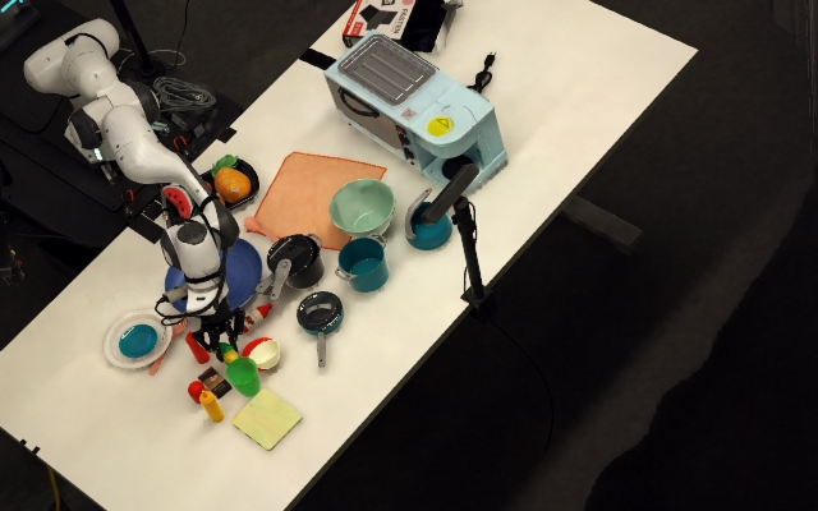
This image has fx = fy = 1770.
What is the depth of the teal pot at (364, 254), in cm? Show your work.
True size ≈ 13.3 cm
Edges: (359, 237), (364, 292)
Size in the image = √((364 - 359)² + (292 - 237)²) = 55 px
Depth = focal length · true size / size in the image = 1770 · 13.3 / 55 = 428.0 cm
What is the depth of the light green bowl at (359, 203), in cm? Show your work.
True size ≈ 16.2 cm
Edges: (328, 208), (394, 208)
Size in the image = 394 - 328 = 66 px
Depth = focal length · true size / size in the image = 1770 · 16.2 / 66 = 434.5 cm
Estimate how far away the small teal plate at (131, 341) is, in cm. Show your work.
True size ≈ 9.5 cm
Edges: (120, 341), (157, 341)
Size in the image = 157 - 120 = 37 px
Depth = focal length · true size / size in the image = 1770 · 9.5 / 37 = 454.5 cm
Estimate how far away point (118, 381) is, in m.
4.271
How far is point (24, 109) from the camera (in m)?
4.937
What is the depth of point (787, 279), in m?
4.987
